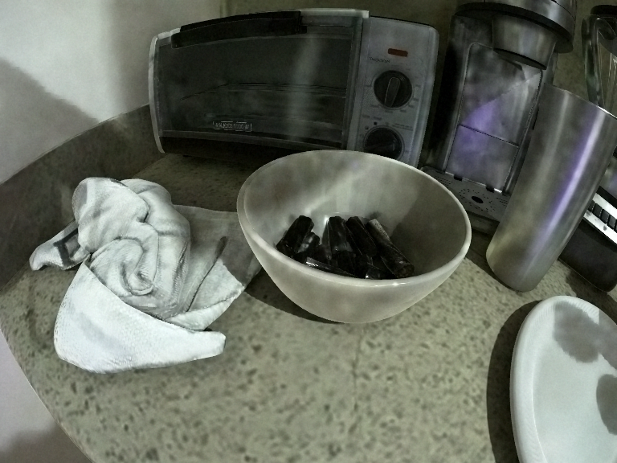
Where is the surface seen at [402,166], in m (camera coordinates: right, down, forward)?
(0.082, -0.056, 0.216)

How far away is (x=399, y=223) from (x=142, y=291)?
0.211 meters

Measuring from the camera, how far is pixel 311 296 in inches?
5.23

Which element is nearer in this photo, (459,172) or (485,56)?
(485,56)

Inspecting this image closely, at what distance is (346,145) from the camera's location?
272mm

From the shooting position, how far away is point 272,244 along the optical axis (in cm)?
20.8

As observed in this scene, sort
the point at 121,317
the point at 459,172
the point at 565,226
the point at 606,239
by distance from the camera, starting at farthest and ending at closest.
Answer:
the point at 459,172, the point at 606,239, the point at 565,226, the point at 121,317

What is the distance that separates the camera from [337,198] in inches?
9.80

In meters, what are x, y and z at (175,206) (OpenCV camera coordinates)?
(-0.148, -0.028, 0.270)

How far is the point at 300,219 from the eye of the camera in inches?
9.01

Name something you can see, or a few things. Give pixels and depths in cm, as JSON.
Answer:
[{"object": "steel tumbler", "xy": [574, 126], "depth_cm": 11.1}, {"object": "crumpled white cloth", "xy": [145, 264], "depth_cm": 15.5}, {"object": "toaster oven", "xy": [353, 94], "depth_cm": 23.9}]

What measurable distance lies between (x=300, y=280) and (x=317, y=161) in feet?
0.450

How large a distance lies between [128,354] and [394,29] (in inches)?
13.51

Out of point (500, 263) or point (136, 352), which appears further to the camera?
point (500, 263)

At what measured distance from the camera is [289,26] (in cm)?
21.2

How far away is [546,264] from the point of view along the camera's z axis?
0.572 ft

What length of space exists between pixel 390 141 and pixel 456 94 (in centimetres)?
15.3

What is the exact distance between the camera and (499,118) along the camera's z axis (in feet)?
0.885
